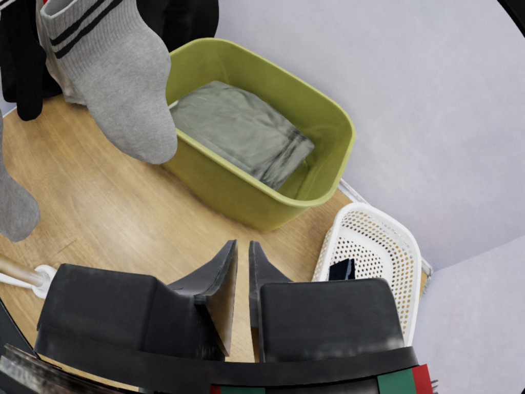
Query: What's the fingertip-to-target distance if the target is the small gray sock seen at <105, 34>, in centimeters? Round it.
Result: 17 cm
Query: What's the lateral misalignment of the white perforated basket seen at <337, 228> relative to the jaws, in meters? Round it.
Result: Right 0.15 m
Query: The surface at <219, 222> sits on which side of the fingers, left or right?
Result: Left
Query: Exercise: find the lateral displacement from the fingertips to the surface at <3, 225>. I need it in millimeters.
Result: Left 233 mm
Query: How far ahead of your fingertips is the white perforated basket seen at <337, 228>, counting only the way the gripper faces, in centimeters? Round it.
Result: 19 cm
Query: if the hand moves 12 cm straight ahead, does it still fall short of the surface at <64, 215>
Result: Yes
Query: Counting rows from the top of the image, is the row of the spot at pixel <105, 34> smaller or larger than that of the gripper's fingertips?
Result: Smaller
